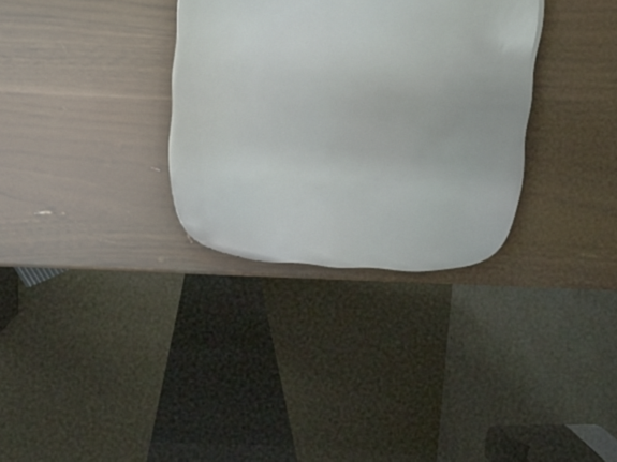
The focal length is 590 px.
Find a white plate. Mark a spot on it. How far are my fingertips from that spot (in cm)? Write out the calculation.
Where the fingertips would meet: pixel (215, 461), depth ≈ 8.6 cm
White plate: pixel (393, 84), depth ≈ 35.7 cm
Forward = object depth - fingertip depth = 35.7 - 8.6 = 27.1 cm
Right of the fingertips ≈ 9.8 cm
Down from the fingertips ≈ -8.7 cm
Straight-line distance = sqrt(forward^2 + right^2 + down^2) = sqrt(27.1^2 + 9.8^2 + (-8.7)^2) = 30.1 cm
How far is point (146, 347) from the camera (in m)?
1.275
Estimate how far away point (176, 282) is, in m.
1.263
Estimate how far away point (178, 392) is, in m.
0.668
